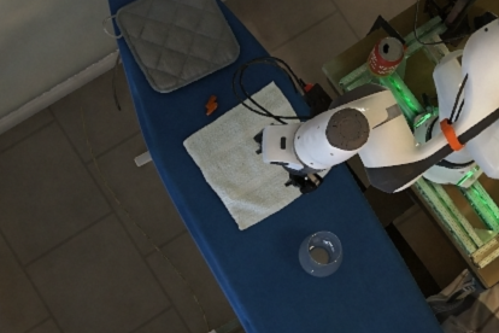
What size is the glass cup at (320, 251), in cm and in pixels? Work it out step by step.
Actual size: about 9.8 cm
Endpoints: (320, 231), (320, 277)
Size in pixels = 277 - 231 = 46 px
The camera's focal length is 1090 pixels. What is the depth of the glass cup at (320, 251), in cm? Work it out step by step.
Distance from the camera = focal length * actual size / size in pixels = 1090 * 9.8 / 46 = 232.2 cm
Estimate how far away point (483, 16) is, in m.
2.416
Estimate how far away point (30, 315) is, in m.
3.041
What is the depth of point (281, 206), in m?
2.252
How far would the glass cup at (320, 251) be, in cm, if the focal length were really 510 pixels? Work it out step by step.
Distance from the camera = focal length * actual size / size in pixels = 510 * 9.8 / 46 = 108.7 cm
